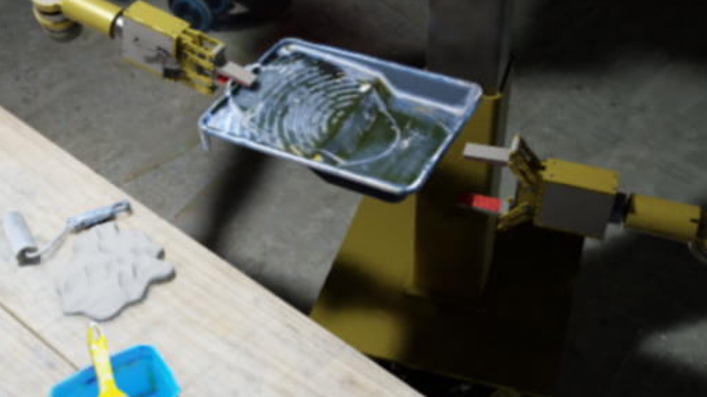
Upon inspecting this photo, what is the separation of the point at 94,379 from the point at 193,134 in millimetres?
1608

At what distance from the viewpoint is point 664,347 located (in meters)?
2.299

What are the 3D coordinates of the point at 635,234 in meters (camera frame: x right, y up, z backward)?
(0.727, -0.094, -2.557)

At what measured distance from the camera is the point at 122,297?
1.466m

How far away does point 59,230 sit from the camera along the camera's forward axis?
1.596 metres

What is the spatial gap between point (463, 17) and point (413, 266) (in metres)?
0.608

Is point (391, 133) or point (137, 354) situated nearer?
point (137, 354)

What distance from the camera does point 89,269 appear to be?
59.13 inches

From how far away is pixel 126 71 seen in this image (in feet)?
10.042

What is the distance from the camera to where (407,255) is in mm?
2117

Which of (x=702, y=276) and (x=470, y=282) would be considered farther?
(x=702, y=276)

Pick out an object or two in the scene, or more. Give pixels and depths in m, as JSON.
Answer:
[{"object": "small grey paint roller", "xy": [24, 243], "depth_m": 1.523}, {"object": "grey cloth rag", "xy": [119, 276], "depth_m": 1.484}, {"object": "paint roller tray", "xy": [405, 120], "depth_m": 1.454}]

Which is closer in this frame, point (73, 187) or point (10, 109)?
point (73, 187)

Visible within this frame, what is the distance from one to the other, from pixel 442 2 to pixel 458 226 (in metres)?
0.481

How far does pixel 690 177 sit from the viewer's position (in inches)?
106.82

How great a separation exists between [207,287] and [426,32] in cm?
188.1

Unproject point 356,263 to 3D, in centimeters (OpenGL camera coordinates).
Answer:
(0.6, -13.8, -210.2)

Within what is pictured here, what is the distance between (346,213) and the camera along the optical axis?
260.6cm
